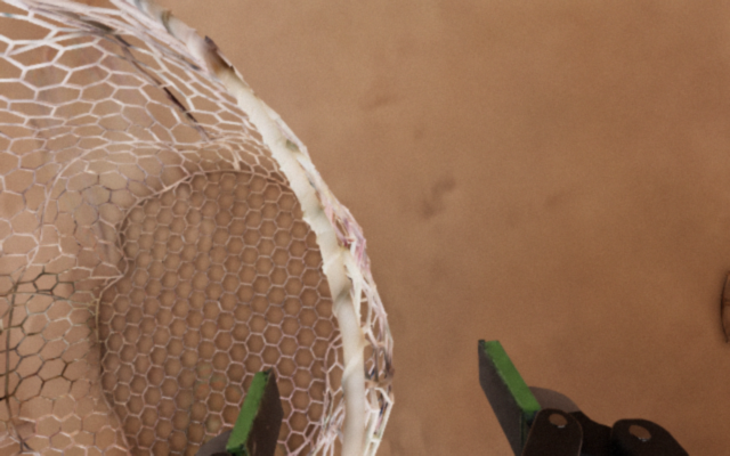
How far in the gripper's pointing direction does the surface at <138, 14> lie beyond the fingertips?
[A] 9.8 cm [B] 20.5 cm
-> A
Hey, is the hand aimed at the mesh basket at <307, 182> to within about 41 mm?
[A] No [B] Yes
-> A
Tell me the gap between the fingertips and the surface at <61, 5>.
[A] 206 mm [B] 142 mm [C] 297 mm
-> C
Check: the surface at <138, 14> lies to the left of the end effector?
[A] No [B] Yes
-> B
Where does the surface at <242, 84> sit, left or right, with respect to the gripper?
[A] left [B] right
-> A
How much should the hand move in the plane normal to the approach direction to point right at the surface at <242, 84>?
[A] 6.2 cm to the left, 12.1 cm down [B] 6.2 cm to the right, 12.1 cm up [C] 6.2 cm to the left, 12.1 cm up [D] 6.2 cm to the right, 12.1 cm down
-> C
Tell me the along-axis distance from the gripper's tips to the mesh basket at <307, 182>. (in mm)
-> 18 mm
